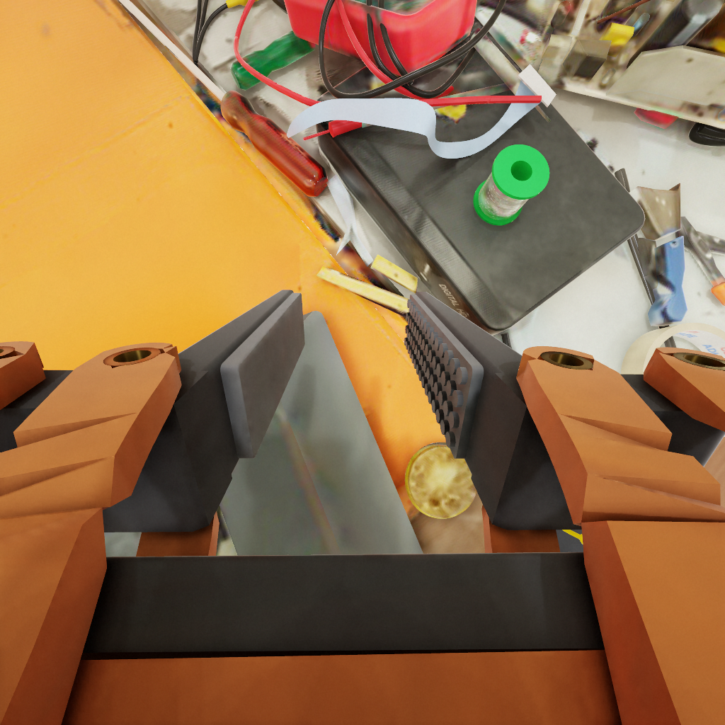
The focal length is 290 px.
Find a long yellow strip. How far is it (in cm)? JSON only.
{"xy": [394, 305], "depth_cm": 22.8}
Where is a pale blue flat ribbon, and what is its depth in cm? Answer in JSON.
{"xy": [353, 109], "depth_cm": 16.6}
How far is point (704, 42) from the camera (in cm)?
21.7
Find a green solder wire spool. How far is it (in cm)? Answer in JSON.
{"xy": [506, 179], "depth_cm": 17.3}
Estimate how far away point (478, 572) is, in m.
0.019
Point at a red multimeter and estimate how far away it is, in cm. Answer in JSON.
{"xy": [378, 28], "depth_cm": 18.5}
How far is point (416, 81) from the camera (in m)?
0.210
